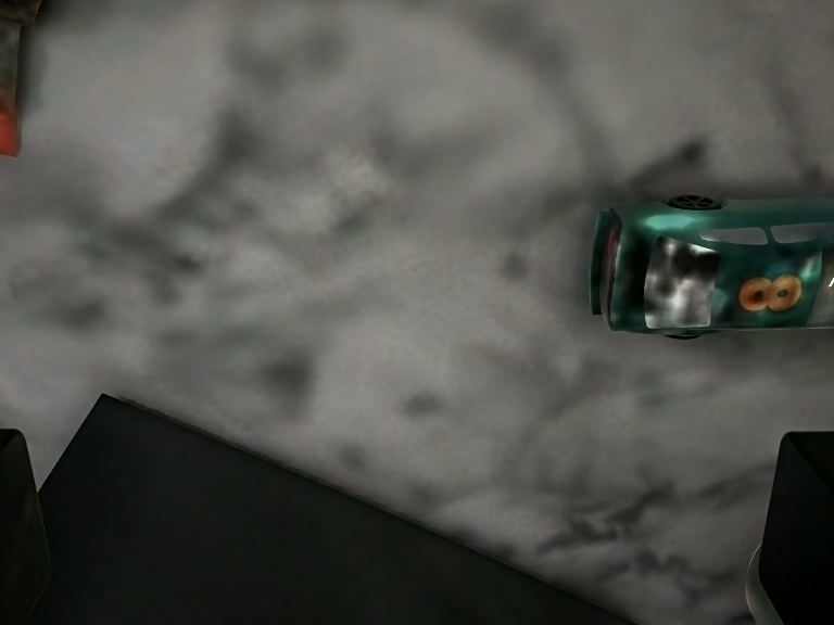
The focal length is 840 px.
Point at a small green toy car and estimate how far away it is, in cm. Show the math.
Location: (652, 252)
Edge pixels: (711, 197), (711, 333)
Apparent size = 333 − 197 = 136 px
Actual size ≈ 2.6 cm
Distance = focal length × actual size ÷ apparent size = 840 × 2.6 ÷ 136 = 16.1 cm
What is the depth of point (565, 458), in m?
0.193
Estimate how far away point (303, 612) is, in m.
0.159
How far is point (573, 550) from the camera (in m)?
0.205
